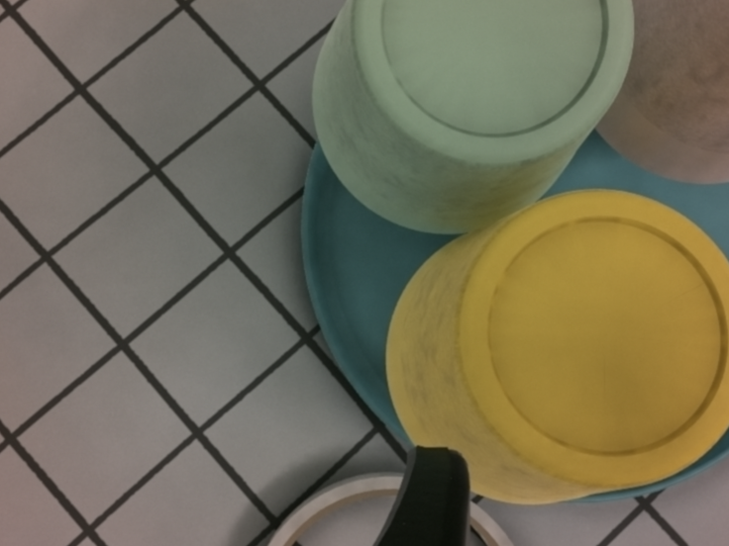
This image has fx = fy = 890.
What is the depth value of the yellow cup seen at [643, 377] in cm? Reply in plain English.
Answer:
Roughly 16.1 cm.
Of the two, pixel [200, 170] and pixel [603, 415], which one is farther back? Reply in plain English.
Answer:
Pixel [200, 170] is more distant.
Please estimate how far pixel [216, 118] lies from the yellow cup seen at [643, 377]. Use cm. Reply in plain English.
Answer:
Approximately 19.5 cm.
